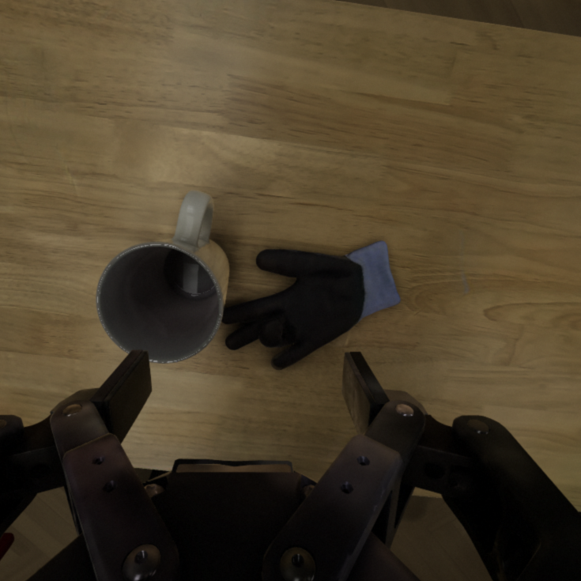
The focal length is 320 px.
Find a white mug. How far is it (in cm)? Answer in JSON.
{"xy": [175, 281], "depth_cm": 32.9}
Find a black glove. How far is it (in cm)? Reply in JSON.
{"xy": [337, 284], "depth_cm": 32.3}
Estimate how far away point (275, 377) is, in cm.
36.4
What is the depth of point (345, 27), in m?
0.285
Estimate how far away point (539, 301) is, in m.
0.345
